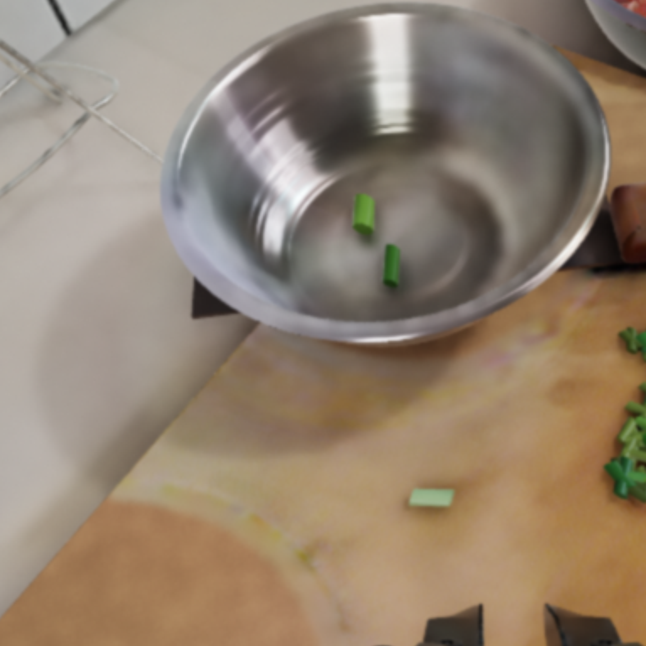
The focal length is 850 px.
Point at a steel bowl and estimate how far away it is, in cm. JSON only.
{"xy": [481, 108], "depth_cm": 36.2}
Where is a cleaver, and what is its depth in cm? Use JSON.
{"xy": [628, 215], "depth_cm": 33.7}
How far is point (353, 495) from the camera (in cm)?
31.0
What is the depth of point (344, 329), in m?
0.28
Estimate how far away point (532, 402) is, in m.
0.32
